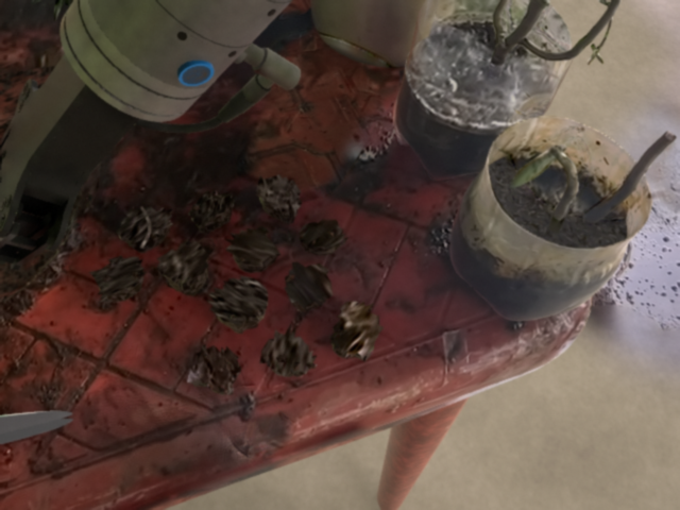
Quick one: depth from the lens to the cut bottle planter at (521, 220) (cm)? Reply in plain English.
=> The depth at the cut bottle planter at (521, 220) is 37.0 cm.
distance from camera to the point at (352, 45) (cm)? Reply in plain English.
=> The picture puts the point at (352, 45) at a depth of 52.5 cm.
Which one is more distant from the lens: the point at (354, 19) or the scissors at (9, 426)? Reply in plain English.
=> Comparing how far the point at (354, 19) and the scissors at (9, 426) are from the camera, the farther is the point at (354, 19).
